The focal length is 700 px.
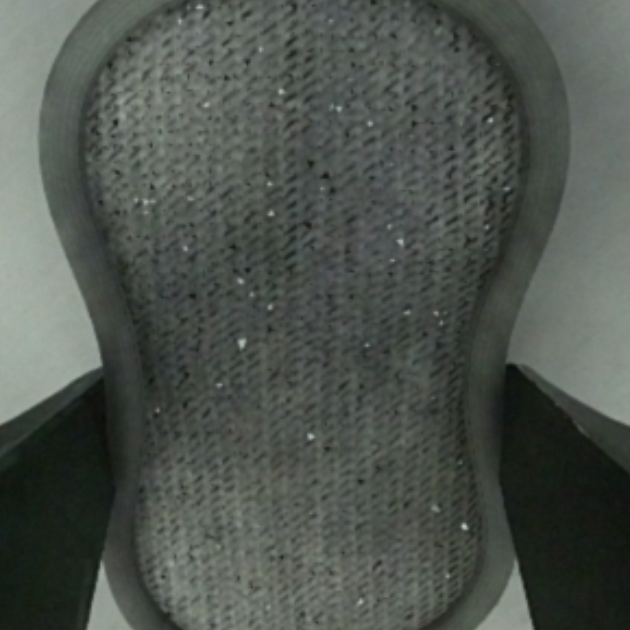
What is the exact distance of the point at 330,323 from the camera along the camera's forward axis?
0.439ft

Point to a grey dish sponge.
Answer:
(330,338)

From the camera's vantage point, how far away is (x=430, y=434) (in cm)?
14.2

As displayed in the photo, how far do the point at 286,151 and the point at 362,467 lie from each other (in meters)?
0.065

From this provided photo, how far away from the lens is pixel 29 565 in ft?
0.323

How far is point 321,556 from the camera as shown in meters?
0.149

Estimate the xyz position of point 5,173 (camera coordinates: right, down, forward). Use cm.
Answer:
(-8.3, -3.7, 18.9)

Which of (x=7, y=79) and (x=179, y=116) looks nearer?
(x=179, y=116)

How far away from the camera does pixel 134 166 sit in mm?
125

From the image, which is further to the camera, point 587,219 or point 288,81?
point 587,219

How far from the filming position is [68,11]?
179 millimetres

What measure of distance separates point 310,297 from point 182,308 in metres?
0.024

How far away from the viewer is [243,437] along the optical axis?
14.0 cm

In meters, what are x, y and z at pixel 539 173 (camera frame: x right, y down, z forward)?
(0.039, -0.024, 0.127)

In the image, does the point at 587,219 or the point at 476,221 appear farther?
the point at 587,219

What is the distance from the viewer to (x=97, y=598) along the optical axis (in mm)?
230

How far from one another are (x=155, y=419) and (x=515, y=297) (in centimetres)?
7.4

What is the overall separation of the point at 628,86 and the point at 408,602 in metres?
0.140
